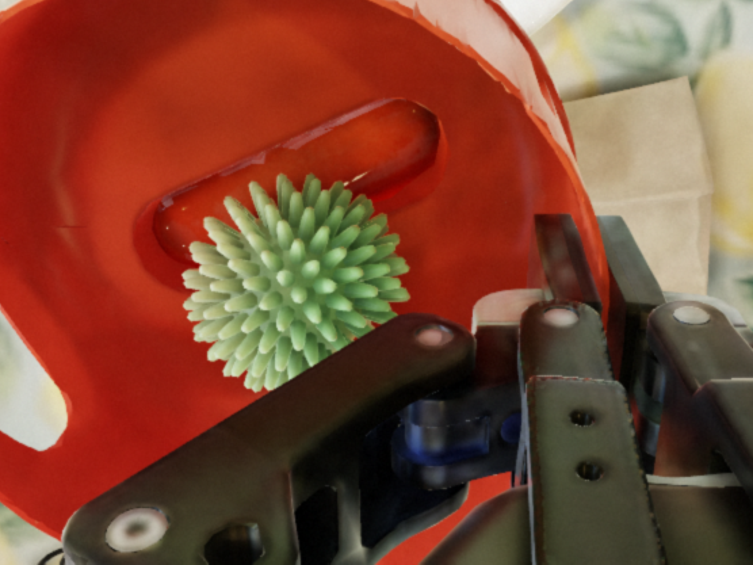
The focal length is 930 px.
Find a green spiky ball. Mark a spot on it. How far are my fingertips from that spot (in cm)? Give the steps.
Where the fingertips would meet: at (572, 262), depth ≈ 17.6 cm
Green spiky ball: at (301, 271), depth ≈ 17.0 cm
Forward = object depth - fingertip depth = 17.0 - 17.6 = -0.6 cm
Right of the fingertips ≈ -5.1 cm
Down from the fingertips ≈ 0.1 cm
Straight-line distance = √(forward² + right² + down²) = √((-0.6)² + (-5.1)² + 0.1²) = 5.1 cm
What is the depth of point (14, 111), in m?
0.181
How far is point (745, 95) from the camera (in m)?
0.330
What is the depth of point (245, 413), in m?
0.108
